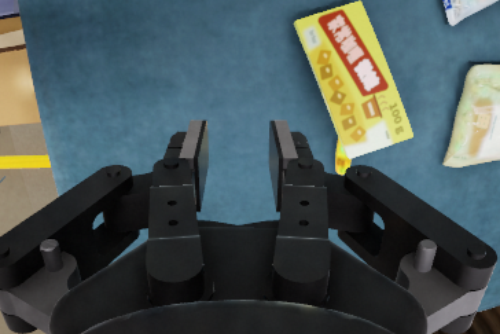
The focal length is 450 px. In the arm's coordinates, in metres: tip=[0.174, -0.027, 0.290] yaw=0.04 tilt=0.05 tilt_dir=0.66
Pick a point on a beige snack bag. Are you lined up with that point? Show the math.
Beige snack bag: pixel (484, 99)
Going straight down, the gripper lands at: (228, 27)
Offset right in the picture ≈ 0.289 m
Offset up in the picture ≈ -0.072 m
Picture right, in the arm's axes = (cos(yaw), sin(yaw)) = (cos(0.04), sin(0.04)) = (0.999, 0.040)
Picture up, in the arm's axes = (-sin(yaw), cos(yaw)) = (-0.040, 0.999)
Move = offset right × picture right + offset up × picture up = 0.289 × (0.999, 0.040) + (-0.072) × (-0.040, 0.999) = (0.292, -0.060) m
New position = tip + move = (0.174, -0.027) + (0.292, -0.060) = (0.466, -0.087) m
Length of the move = √(0.292² + (-0.060)²) = 0.298 m
Lined up (within 0.02 m)? 0.298 ≥ 0.02, so no
